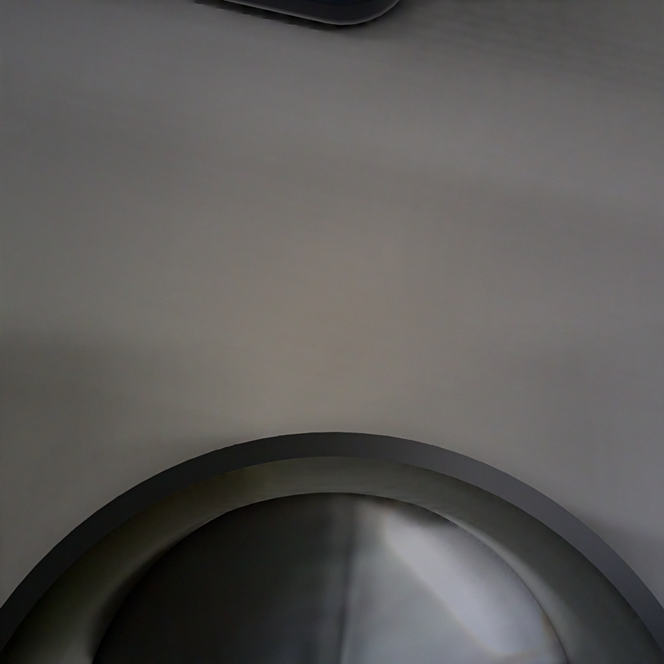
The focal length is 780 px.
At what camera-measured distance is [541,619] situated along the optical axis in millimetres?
93

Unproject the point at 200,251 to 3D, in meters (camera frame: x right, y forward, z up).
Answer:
(-0.021, 0.127, 0.013)

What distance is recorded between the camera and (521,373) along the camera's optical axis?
124 mm

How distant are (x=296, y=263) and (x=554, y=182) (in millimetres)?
45

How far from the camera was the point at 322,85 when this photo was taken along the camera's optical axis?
13.1cm

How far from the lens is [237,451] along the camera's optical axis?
0.070 meters

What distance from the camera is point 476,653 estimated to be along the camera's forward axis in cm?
9.2

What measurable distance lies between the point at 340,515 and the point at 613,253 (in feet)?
0.213

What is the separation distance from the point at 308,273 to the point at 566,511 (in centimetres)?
6.7

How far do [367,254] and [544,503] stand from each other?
6.5 centimetres

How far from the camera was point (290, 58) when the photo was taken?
0.433 feet

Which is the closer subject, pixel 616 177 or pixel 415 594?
pixel 415 594

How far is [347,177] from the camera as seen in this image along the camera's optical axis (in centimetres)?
12.9

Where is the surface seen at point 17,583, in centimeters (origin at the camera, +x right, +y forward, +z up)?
(-4.8, 12.0, -3.9)

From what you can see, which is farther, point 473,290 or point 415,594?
point 473,290

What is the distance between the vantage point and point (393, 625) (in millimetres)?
93

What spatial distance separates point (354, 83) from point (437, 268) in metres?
0.035

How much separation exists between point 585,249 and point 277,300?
0.166ft

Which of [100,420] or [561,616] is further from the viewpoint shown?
[100,420]

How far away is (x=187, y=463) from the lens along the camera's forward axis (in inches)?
2.77

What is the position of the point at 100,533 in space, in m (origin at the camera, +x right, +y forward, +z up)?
(-0.021, 0.069, -0.018)
